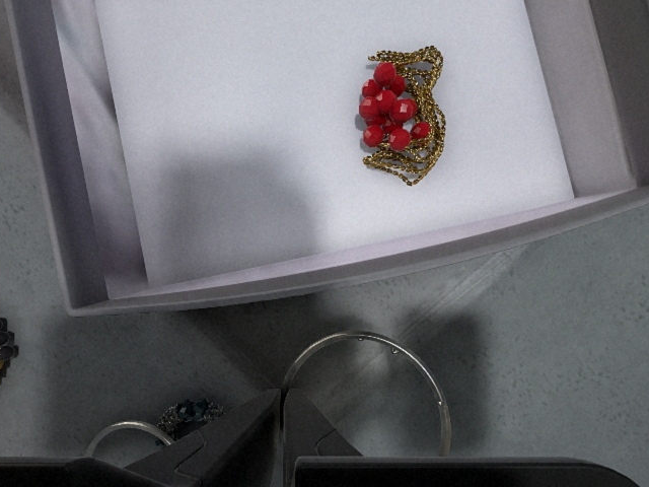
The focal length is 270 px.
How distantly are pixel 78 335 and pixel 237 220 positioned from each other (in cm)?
8.7

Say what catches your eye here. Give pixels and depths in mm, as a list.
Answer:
- silver hoop [363,336]: 84 mm
- dark bead bracelet [206,413]: 112 mm
- gold chain [372,103]: 109 mm

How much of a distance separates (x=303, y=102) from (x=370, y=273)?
84 mm

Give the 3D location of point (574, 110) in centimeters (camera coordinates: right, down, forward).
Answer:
(10.3, -5.5, 11.6)

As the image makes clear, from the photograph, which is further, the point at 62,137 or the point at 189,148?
the point at 189,148

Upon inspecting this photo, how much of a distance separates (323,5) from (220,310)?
146mm

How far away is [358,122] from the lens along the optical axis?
122mm

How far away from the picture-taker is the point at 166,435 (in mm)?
110

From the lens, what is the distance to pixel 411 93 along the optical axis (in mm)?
119

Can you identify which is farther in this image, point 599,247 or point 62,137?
point 599,247

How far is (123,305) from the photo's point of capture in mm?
83

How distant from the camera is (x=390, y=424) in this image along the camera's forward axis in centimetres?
12.3

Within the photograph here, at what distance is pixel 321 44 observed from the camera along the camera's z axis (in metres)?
0.123

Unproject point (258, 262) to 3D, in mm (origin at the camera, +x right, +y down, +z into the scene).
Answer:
(-29, 8, 119)

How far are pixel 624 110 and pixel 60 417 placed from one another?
254mm

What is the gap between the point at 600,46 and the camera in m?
0.103

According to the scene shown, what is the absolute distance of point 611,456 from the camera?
0.125 metres

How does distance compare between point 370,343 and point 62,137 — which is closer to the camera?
point 62,137
